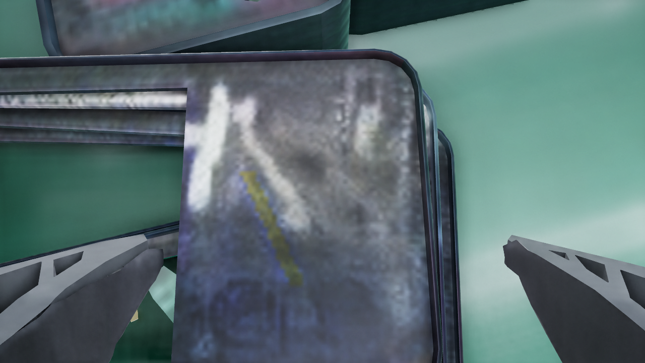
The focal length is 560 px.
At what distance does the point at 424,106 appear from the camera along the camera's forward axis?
0.467ft

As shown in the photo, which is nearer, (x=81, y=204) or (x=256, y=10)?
(x=256, y=10)

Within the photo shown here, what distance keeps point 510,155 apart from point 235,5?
0.097m

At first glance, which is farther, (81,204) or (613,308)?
(81,204)

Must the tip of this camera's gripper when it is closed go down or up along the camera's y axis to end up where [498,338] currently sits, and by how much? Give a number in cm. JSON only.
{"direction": "down", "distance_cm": 3.0}

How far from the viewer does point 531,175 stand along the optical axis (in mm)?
178

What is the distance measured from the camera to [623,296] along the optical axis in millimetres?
86

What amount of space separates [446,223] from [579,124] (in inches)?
2.56

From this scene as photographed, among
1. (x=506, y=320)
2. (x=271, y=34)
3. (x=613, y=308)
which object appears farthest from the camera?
(x=506, y=320)

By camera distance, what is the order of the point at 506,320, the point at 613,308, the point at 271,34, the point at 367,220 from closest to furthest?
the point at 613,308 < the point at 367,220 < the point at 271,34 < the point at 506,320

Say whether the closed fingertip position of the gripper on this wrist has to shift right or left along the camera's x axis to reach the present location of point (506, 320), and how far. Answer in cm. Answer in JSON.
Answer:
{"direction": "right", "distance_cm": 5.4}

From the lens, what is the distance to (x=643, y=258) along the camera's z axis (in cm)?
17.2

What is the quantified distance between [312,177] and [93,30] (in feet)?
0.233

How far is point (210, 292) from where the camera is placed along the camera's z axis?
12.0 cm

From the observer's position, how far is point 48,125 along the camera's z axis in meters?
0.153

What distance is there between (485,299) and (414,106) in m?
0.071

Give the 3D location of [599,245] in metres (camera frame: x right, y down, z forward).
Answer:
(0.086, 0.020, 0.173)

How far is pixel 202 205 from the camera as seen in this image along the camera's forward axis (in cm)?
12.5

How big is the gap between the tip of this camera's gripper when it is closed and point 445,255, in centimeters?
3.9

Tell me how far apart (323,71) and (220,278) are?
0.054 meters

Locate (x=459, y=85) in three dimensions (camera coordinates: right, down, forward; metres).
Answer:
(0.046, -0.032, 0.186)

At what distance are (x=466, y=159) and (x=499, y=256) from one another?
1.27 inches

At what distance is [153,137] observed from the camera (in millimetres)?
162

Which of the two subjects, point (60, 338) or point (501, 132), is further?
point (501, 132)

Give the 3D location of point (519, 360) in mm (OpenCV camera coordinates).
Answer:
(58, 53, 166)

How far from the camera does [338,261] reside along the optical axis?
0.121m

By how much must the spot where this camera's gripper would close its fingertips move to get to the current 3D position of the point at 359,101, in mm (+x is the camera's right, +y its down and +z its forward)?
(7, -36, 5)
